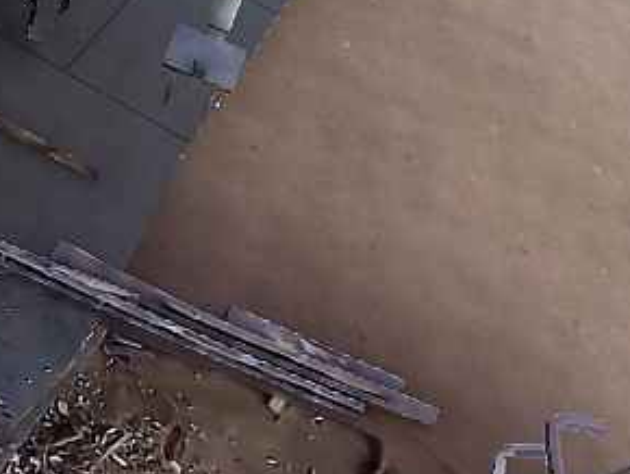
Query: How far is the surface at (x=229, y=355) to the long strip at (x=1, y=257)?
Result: 0.50m.
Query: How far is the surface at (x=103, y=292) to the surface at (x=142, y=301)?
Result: 0.10m.
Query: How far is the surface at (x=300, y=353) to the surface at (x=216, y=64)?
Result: 0.68m.
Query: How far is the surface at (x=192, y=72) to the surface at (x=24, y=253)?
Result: 0.52m.
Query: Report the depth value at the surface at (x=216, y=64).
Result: 2.81m.
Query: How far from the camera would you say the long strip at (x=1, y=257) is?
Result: 2.91m.
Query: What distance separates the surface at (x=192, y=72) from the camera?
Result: 2.78m.
